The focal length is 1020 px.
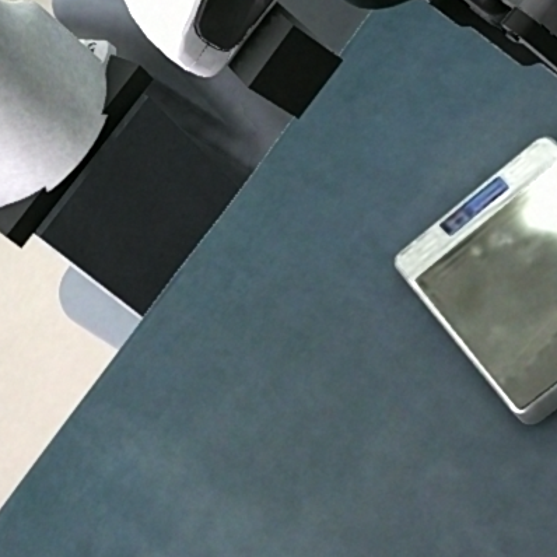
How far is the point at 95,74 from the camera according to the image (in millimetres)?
799

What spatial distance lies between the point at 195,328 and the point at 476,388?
19.6 centimetres

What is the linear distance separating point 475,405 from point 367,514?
0.244 ft

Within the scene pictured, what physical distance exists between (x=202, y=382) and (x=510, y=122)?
231 mm

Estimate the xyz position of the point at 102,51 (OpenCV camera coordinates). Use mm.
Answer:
(-144, -186, 825)

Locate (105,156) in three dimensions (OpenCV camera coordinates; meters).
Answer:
(-0.135, -0.096, 0.789)

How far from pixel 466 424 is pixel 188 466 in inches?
6.55

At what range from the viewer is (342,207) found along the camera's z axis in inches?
24.19

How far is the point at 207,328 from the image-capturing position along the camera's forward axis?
24.55 inches

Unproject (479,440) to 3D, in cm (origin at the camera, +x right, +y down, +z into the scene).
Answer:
(9.5, 7.6, 48.7)

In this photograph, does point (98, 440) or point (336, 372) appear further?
point (98, 440)

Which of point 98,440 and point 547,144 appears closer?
point 547,144

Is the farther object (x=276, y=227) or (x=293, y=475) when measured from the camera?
(x=276, y=227)

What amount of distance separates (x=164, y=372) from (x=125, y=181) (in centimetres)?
23.5

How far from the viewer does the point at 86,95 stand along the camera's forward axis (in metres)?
0.779

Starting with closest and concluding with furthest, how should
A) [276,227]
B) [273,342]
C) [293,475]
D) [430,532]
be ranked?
1. [430,532]
2. [293,475]
3. [273,342]
4. [276,227]

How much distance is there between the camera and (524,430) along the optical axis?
478 millimetres

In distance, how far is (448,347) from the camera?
0.523 m

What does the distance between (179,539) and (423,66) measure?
1.056ft

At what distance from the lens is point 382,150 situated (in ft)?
2.037

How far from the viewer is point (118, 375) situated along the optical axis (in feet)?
2.116

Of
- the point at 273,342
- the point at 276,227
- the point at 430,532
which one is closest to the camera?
the point at 430,532

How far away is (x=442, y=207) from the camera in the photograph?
1.878ft
